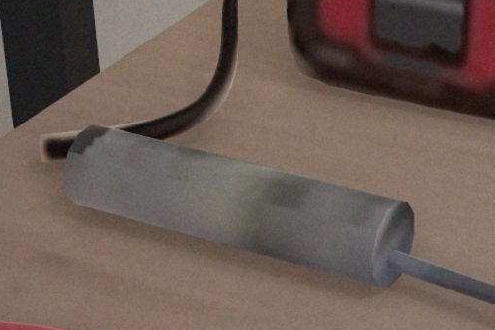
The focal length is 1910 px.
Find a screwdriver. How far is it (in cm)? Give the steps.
Pixel: (171, 188)
Edges: (348, 278), (369, 192)
Size in the image = sqrt((369 - 348)^2 + (278 - 192)^2) = 89 px
Actual size ≈ 2.6 cm
Distance from the camera = focal length * actual size / size in the image = 1910 * 2.6 / 89 = 55.8 cm
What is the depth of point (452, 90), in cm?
66.8
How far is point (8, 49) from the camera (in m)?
1.176
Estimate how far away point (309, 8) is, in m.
0.684
